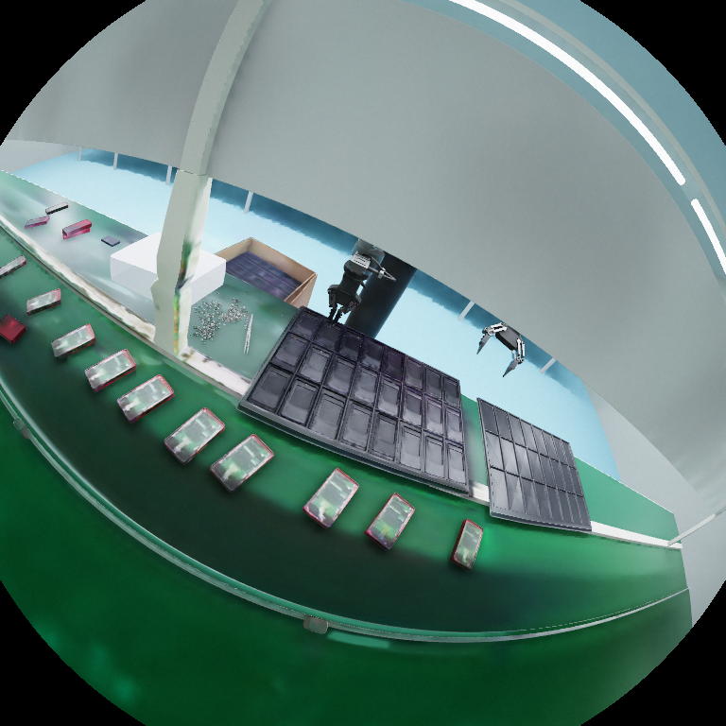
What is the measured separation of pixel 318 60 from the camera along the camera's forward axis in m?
0.209

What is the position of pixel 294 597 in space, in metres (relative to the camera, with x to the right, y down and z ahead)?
(-0.114, 0.390, 0.365)

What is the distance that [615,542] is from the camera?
0.744 m

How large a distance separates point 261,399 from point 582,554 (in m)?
1.136

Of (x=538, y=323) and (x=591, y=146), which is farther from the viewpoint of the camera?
(x=538, y=323)

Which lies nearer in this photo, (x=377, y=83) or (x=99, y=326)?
(x=377, y=83)

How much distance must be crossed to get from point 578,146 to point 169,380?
2.625 feet

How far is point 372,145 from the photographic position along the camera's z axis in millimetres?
274

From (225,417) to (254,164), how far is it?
466 millimetres

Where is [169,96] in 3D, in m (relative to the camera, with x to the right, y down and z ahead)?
(-0.296, -0.408, 0.238)

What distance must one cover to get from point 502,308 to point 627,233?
220 mm

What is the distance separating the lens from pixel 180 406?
0.509 m

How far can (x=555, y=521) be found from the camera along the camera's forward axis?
67.5cm

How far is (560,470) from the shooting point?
2.855ft

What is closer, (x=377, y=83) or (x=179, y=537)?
(x=377, y=83)

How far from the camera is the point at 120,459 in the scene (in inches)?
14.88

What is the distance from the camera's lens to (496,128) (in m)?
0.227
